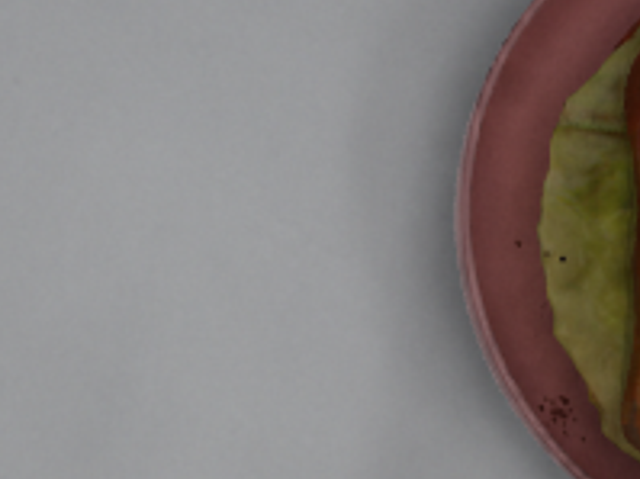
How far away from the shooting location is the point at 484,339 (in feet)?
1.325

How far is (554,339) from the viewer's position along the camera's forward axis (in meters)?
0.436

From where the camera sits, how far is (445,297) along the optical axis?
0.438m

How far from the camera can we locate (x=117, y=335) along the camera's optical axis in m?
0.423

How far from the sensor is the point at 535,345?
43.4cm

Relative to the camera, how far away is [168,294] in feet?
1.401

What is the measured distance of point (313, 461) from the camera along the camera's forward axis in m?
0.426

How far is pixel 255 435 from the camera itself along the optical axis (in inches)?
16.72

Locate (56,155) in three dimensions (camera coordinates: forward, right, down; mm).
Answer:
(428, -82, -26)

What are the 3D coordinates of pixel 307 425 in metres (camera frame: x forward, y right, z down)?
(0.427, -0.004, 0.058)
